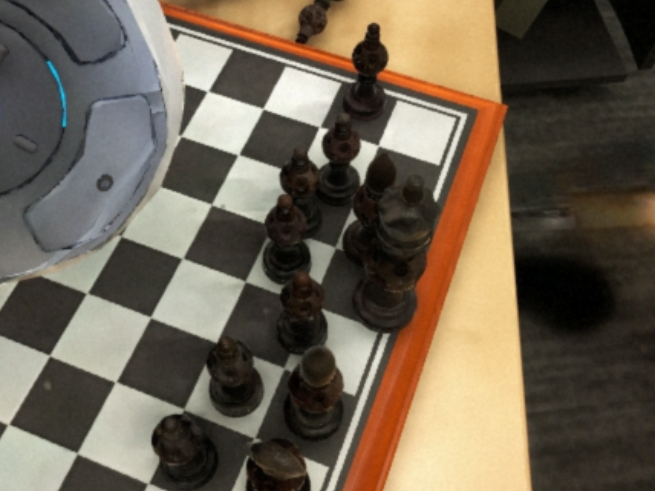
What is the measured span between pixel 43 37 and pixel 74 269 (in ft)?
0.989

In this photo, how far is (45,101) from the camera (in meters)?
0.122

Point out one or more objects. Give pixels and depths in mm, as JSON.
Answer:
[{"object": "black king", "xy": [387, 280], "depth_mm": 338}, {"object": "black pawn", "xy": [329, 187], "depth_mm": 419}, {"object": "black bishop", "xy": [306, 406], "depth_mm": 316}]

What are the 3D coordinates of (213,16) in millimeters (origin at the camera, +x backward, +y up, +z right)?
(-530, 172, -85)

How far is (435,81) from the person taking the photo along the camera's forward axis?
1.658 ft

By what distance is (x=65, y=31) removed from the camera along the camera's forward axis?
119 mm

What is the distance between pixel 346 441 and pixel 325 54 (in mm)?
265

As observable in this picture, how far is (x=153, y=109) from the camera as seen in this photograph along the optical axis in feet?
0.449

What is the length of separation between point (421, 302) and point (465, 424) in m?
0.070

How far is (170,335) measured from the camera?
1.257 feet

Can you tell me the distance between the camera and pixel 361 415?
36.5 cm

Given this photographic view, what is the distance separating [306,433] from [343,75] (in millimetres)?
244

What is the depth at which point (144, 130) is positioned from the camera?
13.6 centimetres

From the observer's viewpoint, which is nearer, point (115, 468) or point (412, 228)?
point (412, 228)

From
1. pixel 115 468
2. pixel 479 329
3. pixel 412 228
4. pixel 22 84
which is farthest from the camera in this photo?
pixel 479 329

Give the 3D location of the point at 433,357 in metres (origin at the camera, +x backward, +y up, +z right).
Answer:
(-0.404, -0.063, 0.060)

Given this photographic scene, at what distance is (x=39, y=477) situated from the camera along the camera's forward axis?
1.127 feet

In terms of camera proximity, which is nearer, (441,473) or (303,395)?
(303,395)
